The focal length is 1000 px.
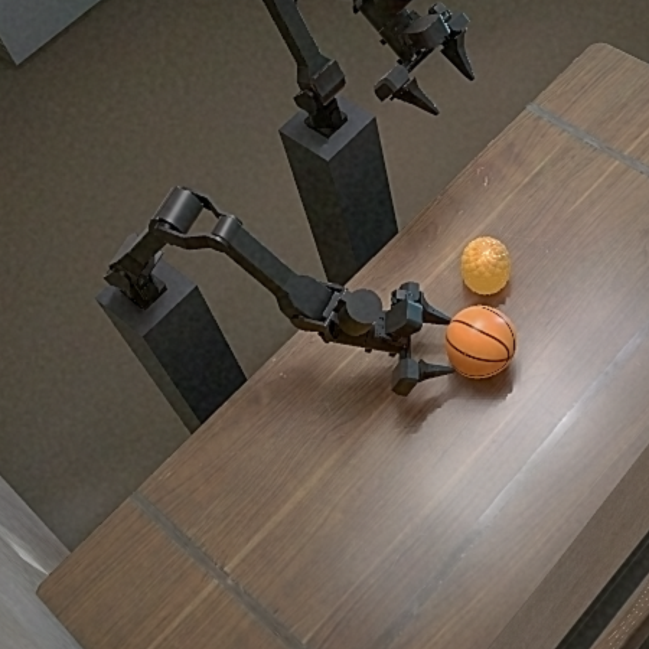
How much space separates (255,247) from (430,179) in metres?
1.569

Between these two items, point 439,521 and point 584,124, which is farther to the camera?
point 584,124

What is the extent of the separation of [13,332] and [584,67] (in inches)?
72.48

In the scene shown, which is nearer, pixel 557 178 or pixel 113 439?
pixel 557 178

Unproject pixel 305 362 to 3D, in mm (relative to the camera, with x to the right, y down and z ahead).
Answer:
(-33, 66, 1740)

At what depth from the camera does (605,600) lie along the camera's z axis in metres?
0.650

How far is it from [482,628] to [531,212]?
760mm

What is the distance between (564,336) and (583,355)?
4.7 cm

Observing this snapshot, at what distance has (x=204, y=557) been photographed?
1586 millimetres

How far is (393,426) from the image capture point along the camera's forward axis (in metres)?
1.645

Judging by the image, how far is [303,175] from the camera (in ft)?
6.933

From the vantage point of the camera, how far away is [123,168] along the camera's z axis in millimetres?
3268

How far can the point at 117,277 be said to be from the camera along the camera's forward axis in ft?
5.813

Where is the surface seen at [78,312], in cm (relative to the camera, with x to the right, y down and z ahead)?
(-72.7, -3.5, 299.7)

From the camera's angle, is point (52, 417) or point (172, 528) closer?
point (172, 528)

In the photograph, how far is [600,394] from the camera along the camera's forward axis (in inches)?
63.20

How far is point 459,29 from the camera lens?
5.241 feet
